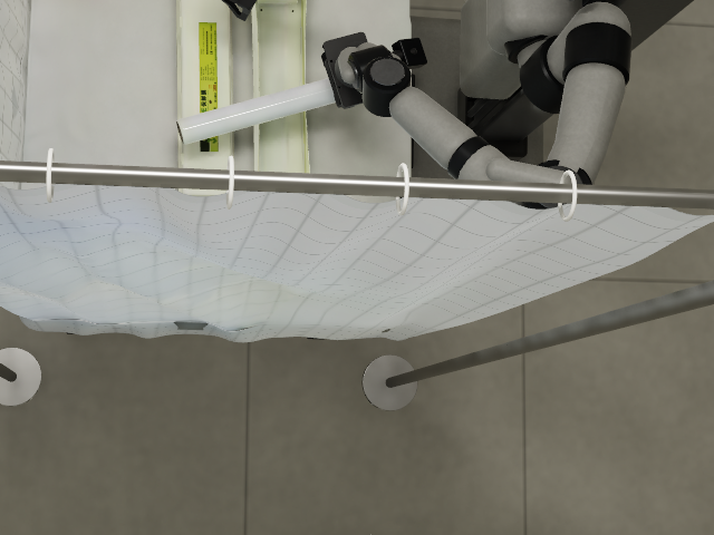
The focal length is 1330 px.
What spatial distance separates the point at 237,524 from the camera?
275.3 centimetres

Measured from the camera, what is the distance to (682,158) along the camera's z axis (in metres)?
3.026

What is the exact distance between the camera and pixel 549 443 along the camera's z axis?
2884mm

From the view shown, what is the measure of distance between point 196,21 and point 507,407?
3.917 ft

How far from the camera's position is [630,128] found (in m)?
3.016

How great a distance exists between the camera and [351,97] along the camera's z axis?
1.933 metres

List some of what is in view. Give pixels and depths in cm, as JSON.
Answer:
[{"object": "long white cylinder", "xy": [296, 99], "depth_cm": 200.0}]

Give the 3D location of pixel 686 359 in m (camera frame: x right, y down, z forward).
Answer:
(0.734, 0.205, 2.962)

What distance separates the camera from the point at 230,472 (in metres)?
2.765

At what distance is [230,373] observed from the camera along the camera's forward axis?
2.793m

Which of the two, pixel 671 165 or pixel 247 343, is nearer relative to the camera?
pixel 247 343

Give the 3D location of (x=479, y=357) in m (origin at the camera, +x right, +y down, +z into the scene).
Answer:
(0.189, 0.139, 2.059)

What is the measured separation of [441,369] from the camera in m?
2.318

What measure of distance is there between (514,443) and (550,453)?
82mm

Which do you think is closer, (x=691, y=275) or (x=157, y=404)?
(x=157, y=404)

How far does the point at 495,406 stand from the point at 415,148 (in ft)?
1.941

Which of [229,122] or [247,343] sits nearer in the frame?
[229,122]

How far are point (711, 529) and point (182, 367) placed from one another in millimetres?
1207
